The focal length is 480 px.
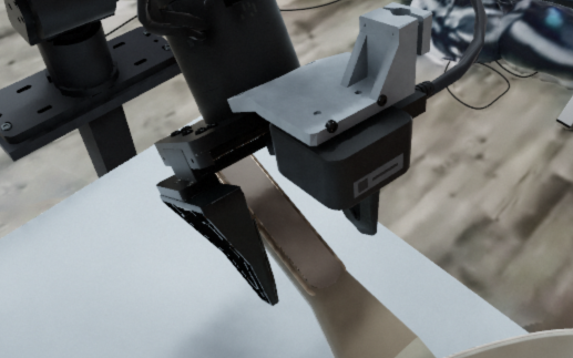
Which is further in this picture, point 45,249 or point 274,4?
point 45,249

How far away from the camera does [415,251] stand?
0.421 meters

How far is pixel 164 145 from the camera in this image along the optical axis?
240 mm

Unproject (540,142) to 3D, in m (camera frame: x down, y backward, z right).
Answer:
(-0.123, -1.589, 0.850)

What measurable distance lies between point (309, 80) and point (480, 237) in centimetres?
127.8

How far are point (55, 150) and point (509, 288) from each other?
1354 mm

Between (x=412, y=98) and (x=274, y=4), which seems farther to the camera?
(x=274, y=4)

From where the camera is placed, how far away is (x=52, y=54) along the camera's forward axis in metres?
0.455

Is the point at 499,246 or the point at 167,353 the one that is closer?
the point at 167,353

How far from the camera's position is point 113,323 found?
0.369 m

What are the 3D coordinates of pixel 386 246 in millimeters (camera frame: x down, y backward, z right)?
(60, -423, 89)

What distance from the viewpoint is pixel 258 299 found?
0.386 m

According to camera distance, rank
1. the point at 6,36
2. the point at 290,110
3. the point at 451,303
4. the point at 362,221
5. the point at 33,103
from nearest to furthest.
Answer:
the point at 290,110
the point at 362,221
the point at 451,303
the point at 33,103
the point at 6,36

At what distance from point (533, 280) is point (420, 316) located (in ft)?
3.422

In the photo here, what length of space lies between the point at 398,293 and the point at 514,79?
166.9 cm

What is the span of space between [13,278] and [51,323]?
0.054 metres

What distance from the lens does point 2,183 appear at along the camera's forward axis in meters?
1.385

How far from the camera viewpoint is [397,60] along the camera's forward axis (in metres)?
0.170

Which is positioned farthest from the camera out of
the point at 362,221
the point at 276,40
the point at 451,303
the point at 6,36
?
the point at 6,36

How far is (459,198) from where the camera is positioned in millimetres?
1420

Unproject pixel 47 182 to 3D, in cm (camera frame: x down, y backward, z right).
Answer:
(1.0, -139.4, -68.4)

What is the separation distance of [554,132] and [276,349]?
159.2 cm

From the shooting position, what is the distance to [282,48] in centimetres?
22.9
